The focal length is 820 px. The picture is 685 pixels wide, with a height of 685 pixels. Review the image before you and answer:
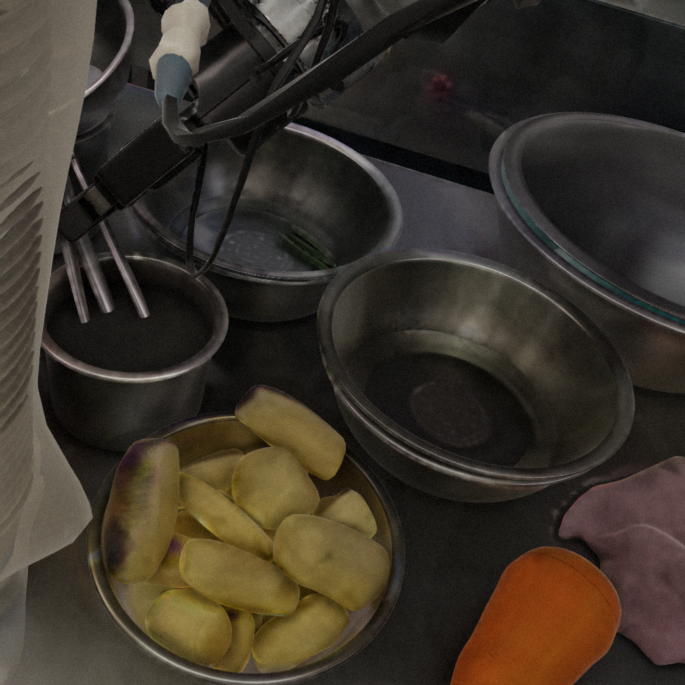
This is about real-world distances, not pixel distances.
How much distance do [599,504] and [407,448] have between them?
190mm

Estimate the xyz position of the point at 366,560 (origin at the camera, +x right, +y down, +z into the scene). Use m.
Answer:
(0.013, 0.121, 0.451)

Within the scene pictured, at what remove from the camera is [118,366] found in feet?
1.768

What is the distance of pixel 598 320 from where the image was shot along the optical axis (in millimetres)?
658

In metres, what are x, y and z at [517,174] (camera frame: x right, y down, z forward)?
(0.153, -0.147, 0.713)

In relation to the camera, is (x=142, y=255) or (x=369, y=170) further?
(x=369, y=170)

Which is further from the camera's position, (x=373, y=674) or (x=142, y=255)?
(x=142, y=255)

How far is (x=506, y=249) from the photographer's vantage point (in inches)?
28.89

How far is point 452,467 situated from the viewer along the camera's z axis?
1.687 ft

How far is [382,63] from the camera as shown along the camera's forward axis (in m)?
1.832

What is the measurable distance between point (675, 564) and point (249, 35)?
0.444 metres

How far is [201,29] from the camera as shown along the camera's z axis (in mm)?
258

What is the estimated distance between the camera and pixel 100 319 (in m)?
0.567

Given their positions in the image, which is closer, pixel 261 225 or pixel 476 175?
pixel 261 225

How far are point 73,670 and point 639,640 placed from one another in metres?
0.357

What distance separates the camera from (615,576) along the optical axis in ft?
1.842

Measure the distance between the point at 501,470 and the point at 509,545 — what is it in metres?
0.103
